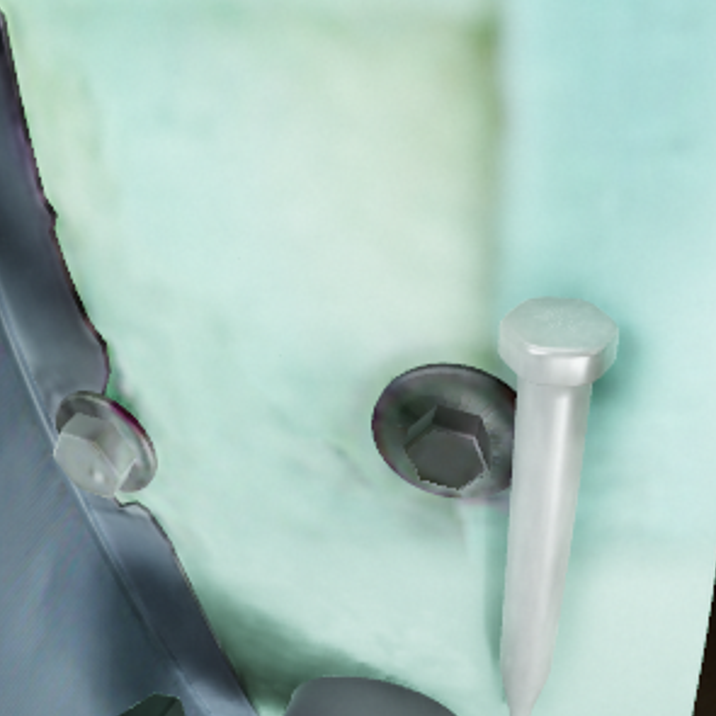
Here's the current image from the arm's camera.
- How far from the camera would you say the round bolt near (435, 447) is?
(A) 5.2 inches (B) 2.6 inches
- (A) 5.2 inches
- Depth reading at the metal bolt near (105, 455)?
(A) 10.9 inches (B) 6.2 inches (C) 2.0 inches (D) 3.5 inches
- (B) 6.2 inches
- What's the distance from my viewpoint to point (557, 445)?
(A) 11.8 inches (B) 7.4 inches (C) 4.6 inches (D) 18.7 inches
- (C) 4.6 inches
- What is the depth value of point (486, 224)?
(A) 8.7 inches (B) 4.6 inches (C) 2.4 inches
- (B) 4.6 inches
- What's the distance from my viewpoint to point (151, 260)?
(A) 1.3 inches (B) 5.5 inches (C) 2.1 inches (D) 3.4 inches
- (B) 5.5 inches
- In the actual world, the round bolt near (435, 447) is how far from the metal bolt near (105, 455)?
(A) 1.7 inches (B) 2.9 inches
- (B) 2.9 inches
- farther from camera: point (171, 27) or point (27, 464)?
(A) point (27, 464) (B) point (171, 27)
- (A) point (27, 464)
